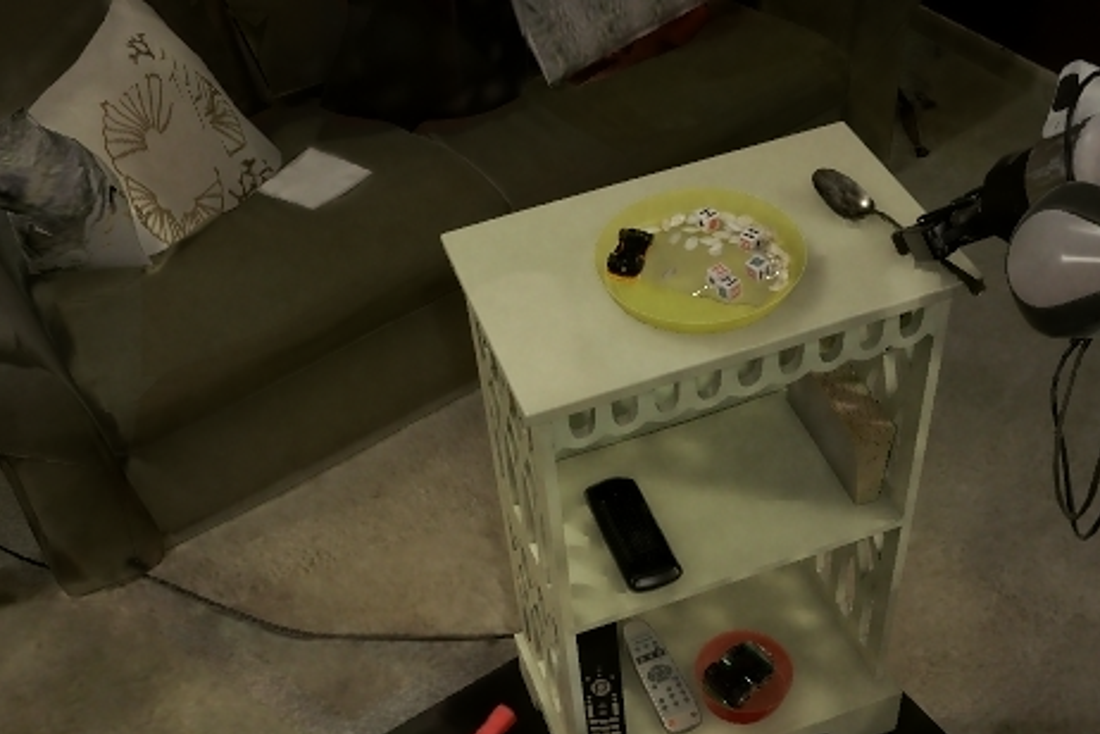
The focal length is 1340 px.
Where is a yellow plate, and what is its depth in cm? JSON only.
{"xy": [641, 215], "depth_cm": 123.6}
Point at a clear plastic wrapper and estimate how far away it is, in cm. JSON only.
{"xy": [753, 268], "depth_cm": 115.9}
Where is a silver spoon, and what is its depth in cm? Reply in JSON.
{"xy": [839, 191], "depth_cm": 123.3}
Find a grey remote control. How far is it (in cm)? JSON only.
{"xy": [675, 708], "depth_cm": 163.1}
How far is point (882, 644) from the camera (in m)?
1.594
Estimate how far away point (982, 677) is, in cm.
218.1
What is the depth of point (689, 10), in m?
2.785
